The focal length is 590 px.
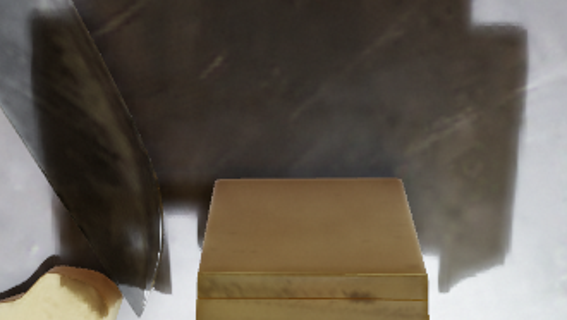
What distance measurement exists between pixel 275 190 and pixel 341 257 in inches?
1.80

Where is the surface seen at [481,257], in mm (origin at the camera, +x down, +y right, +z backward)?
(31, 64, -189)

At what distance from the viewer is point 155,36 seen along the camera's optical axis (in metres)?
0.173

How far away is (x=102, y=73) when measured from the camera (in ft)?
0.566

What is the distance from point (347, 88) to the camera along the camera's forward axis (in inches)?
6.93

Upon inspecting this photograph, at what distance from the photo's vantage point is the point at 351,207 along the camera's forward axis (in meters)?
0.159

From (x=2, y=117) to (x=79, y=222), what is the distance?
0.128 ft

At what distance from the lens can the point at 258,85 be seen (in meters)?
0.176

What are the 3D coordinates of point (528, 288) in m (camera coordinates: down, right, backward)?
(0.042, 0.080, -0.191)

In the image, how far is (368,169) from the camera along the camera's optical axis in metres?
0.182

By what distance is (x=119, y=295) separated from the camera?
7.47 inches

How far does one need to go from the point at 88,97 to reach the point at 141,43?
0.022 m

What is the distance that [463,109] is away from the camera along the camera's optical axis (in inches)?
6.98

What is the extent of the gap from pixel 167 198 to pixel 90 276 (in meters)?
0.035

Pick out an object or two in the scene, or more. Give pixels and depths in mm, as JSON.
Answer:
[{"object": "knife", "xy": [23, 45], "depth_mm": 170}]
